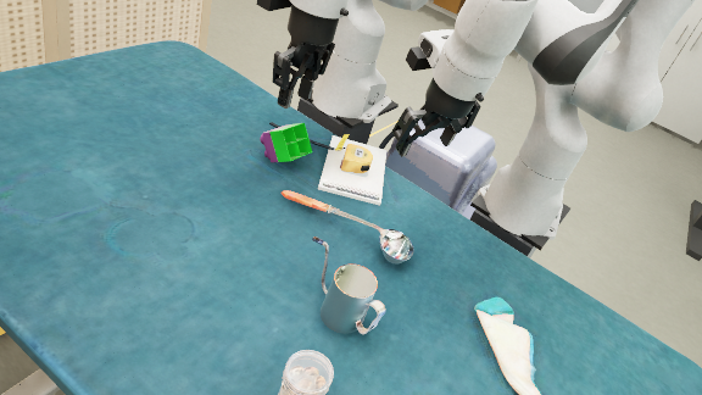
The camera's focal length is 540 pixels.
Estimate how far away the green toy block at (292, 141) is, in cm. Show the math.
Real size ~ 6.9 cm
Endpoints: (274, 147), (308, 137)
Apparent size = sqrt((308 - 274)**2 + (147 - 137)**2) = 35 px
Distance = focal length * real size / apparent size = 540 * 6.9 / 35 = 106.5 cm
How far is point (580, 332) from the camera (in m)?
0.933
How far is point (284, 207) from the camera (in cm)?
96.7
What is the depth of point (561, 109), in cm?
99.9
